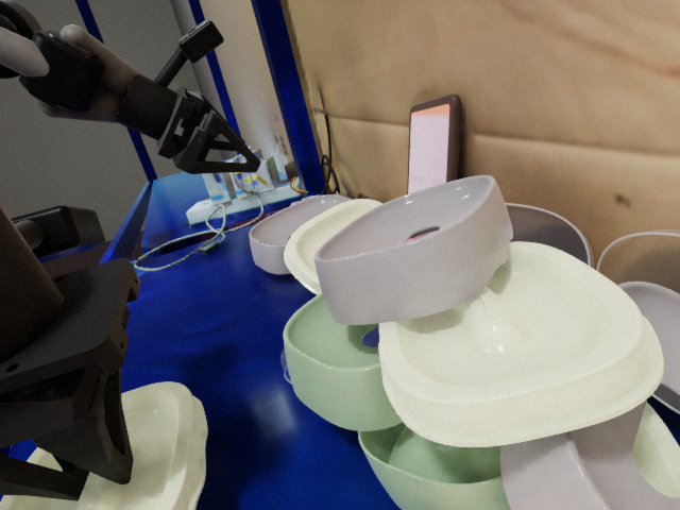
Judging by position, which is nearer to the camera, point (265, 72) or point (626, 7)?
point (626, 7)

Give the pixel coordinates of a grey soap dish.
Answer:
(442, 279)

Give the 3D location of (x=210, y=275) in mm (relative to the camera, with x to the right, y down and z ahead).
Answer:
(-167, 27, 550)

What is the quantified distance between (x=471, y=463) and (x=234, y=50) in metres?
1.291

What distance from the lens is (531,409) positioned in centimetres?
12.3

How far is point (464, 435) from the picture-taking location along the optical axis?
0.428 ft

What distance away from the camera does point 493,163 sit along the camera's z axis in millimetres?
315

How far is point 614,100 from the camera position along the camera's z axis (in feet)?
0.697

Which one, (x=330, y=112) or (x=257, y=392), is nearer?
(x=257, y=392)

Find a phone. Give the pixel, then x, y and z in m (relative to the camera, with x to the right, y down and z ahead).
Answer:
(438, 125), at (0.080, -0.105, 0.344)

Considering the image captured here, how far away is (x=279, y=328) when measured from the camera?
1.258ft

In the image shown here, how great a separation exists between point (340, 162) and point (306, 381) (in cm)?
48.3

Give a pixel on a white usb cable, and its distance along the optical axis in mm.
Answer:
(205, 250), 631 mm

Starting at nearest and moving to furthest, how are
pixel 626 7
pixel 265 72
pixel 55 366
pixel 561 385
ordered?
pixel 561 385 → pixel 55 366 → pixel 626 7 → pixel 265 72

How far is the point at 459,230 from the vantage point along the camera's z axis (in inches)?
7.32

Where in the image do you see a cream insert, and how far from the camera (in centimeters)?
(540, 320), 17.5 centimeters

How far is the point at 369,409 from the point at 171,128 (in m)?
0.359

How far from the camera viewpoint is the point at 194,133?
1.422 feet

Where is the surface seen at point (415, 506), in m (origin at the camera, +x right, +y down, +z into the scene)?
(0.031, 0.104, 0.175)

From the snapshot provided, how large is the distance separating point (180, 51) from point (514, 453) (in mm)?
465

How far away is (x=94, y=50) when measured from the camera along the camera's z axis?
391 mm
